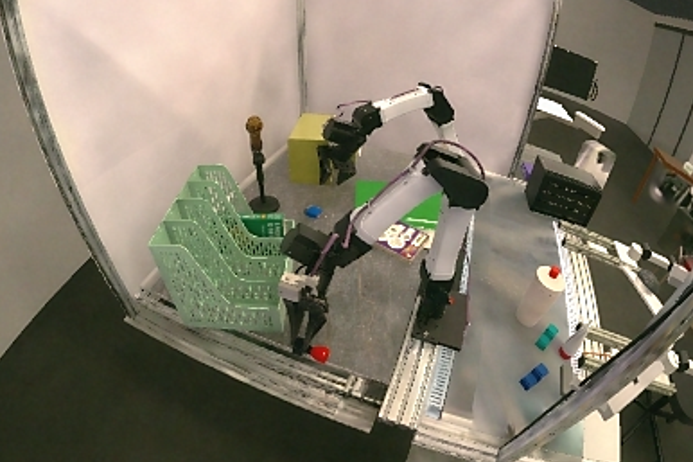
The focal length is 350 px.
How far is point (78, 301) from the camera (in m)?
1.886
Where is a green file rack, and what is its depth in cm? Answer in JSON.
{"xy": [173, 236], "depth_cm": 72.4}
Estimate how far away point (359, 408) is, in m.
0.744
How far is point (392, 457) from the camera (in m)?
1.288
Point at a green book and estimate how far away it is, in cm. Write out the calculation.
Pixel: (271, 222)
Opposite edges: (244, 225), (285, 225)
Apparent size = 285 − 244 = 41 px
Actual size ≈ 11.2 cm
Depth = focal length × actual size / apparent size = 350 × 11.2 / 41 = 95.6 cm
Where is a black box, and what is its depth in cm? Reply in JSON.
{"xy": [548, 186], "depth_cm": 106.3}
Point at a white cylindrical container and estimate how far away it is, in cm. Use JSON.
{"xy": [528, 317], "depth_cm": 77.9}
